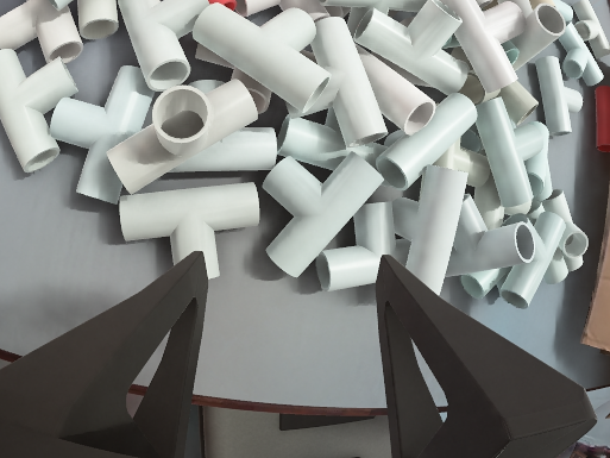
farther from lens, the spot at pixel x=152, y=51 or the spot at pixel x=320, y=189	The spot at pixel x=320, y=189
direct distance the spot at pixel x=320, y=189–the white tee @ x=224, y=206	51 millimeters
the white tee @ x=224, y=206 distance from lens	193 millimeters
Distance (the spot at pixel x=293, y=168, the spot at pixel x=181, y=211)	63 millimeters
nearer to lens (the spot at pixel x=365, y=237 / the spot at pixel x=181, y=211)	The spot at pixel x=181, y=211
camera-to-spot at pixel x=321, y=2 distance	204 millimeters
